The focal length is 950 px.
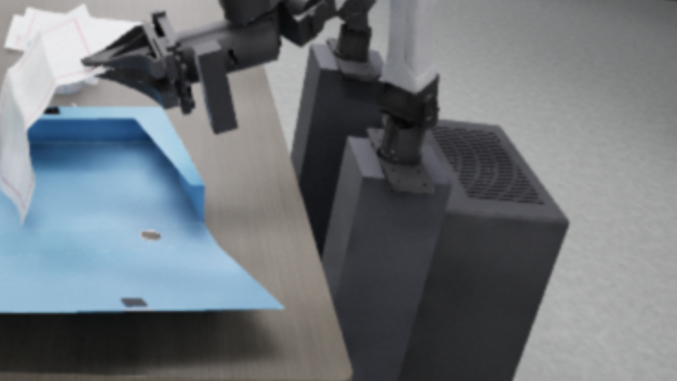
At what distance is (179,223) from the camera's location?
1178 mm

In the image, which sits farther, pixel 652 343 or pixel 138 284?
pixel 652 343

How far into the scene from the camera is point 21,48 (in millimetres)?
1593

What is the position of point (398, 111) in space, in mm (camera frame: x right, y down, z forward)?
(87, -115, 1407)

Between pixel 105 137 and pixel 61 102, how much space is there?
0.492ft

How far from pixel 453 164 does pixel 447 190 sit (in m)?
0.295

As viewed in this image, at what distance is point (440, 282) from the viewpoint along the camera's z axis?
1.631 meters

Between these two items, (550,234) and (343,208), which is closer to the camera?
(343,208)

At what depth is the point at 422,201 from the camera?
144.7 cm

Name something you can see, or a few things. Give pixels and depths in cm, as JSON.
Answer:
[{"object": "white document sheet", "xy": [46, 70], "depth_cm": 105.4}, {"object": "blue file box", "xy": [120, 190], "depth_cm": 122.6}]

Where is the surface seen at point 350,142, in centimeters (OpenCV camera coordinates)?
(1.9, -7.5, 151.3)

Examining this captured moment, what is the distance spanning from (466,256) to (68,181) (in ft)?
2.301

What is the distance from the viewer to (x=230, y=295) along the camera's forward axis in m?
0.954

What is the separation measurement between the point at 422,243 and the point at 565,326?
1210 mm

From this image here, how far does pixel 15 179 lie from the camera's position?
1116 millimetres

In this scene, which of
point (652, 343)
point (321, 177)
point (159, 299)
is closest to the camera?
point (159, 299)

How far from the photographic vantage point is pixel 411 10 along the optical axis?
129.1 cm

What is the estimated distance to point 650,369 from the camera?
245.1 centimetres
